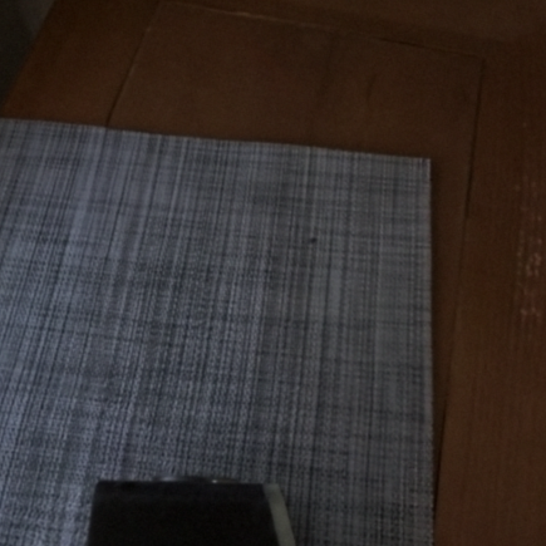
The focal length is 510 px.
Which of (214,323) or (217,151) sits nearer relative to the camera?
(214,323)

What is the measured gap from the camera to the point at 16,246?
1.050 feet

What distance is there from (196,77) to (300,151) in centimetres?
10.3

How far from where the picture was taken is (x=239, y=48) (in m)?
0.407

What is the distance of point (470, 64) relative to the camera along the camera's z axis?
41.3cm

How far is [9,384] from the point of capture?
0.282m

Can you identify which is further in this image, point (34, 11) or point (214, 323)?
point (34, 11)

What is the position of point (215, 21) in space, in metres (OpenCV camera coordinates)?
(-0.047, -0.196, 0.417)

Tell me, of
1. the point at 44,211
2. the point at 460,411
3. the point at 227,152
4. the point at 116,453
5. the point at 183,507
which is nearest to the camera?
the point at 183,507

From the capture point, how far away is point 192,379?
0.294 metres

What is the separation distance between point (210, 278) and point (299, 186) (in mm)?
90

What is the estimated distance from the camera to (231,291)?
0.320m

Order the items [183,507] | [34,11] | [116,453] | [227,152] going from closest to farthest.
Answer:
[183,507], [116,453], [227,152], [34,11]

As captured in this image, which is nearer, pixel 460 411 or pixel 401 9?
pixel 460 411

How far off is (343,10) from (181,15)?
127 millimetres

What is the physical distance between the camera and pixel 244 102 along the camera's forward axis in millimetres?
385

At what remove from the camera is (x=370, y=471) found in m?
0.280

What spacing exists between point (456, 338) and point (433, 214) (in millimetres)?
87

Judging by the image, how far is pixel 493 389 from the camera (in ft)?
1.002

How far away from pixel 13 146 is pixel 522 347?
357mm

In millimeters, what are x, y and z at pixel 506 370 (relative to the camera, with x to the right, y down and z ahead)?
(136, 58, 311)

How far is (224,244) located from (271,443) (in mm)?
129

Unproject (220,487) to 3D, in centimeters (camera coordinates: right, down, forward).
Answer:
(-1.9, 7.9, 18.1)
